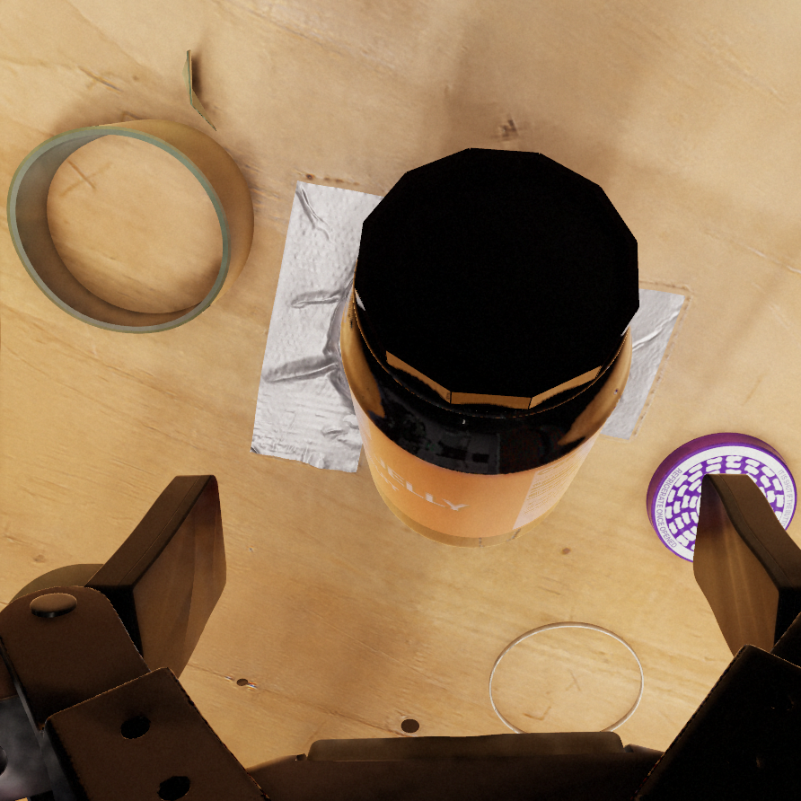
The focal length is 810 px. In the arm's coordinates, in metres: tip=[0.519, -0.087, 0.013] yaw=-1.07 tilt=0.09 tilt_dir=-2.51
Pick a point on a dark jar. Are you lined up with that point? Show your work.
Dark jar: pixel (515, 351)
Where the gripper would land: (461, 443)
Error right in the picture ≈ 0.011 m
Error up in the picture ≈ 0.022 m
Picture right, in the arm's axes = (cos(yaw), sin(yaw)) = (cos(-1.07), sin(-1.07)) = (0.480, -0.877)
Picture up, in the arm's axes = (-sin(yaw), cos(yaw)) = (0.877, 0.480)
Move = error right × picture right + error up × picture up = 0.011 × (0.480, -0.877) + 0.022 × (0.877, 0.480) = (0.025, 0.001) m
Target = tip + move = (0.519, -0.087) + (0.025, 0.001) = (0.544, -0.086) m
Length of the move = √(0.025² + 0.001²) = 0.025 m
Lined up (within 0.02 m)? 0.025 ≥ 0.02, so no
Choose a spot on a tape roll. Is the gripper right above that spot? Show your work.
Tape roll: pixel (33, 202)
Where the gripper would land: (461, 443)
Error right in the picture ≈ -0.162 m
Error up in the picture ≈ 0.021 m
Picture right, in the arm's axes = (cos(yaw), sin(yaw)) = (cos(-1.07), sin(-1.07)) = (0.480, -0.877)
Picture up, in the arm's axes = (-sin(yaw), cos(yaw)) = (0.877, 0.480)
Move = error right × picture right + error up × picture up = -0.162 × (0.480, -0.877) + 0.021 × (0.877, 0.480) = (-0.059, 0.152) m
Target = tip + move = (0.519, -0.087) + (-0.059, 0.152) = (0.460, 0.065) m
Length of the move = √((-0.059)² + 0.152²) = 0.163 m
Lined up (within 0.02 m)? 0.163 ≥ 0.02, so no
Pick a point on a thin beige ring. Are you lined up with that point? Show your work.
Thin beige ring: pixel (631, 711)
Where the gripper would land: (461, 443)
Error right in the picture ≈ 0.090 m
Error up in the picture ≈ -0.248 m
Picture right, in the arm's axes = (cos(yaw), sin(yaw)) = (cos(-1.07), sin(-1.07)) = (0.480, -0.877)
Picture up, in the arm's axes = (-sin(yaw), cos(yaw)) = (0.877, 0.480)
Move = error right × picture right + error up × picture up = 0.090 × (0.480, -0.877) + (-0.248) × (0.877, 0.480) = (-0.174, -0.198) m
Target = tip + move = (0.519, -0.087) + (-0.174, -0.198) = (0.345, -0.285) m
Length of the move = √((-0.174)² + (-0.198)²) = 0.264 m
Lined up (within 0.02 m)? 0.264 ≥ 0.02, so no
